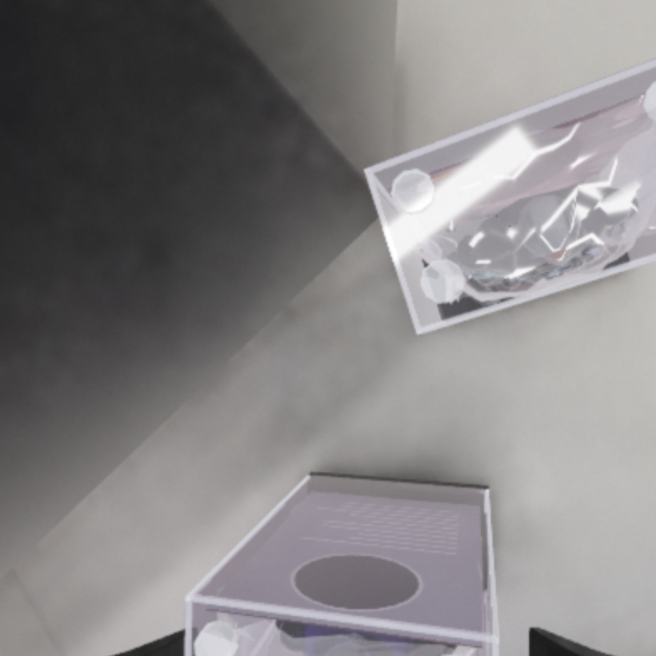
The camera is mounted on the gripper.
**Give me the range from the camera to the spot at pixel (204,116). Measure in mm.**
Around 86 mm.

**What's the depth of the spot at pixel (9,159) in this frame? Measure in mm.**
Its depth is about 68 mm.

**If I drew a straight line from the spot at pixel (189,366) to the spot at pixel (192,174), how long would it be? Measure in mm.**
About 109 mm apart.

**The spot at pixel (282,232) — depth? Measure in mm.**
The spot at pixel (282,232) sits about 152 mm away.

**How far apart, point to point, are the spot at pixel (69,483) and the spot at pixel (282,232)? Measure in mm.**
It's about 133 mm.

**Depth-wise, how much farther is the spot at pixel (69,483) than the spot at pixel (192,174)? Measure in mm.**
114 mm, approximately.

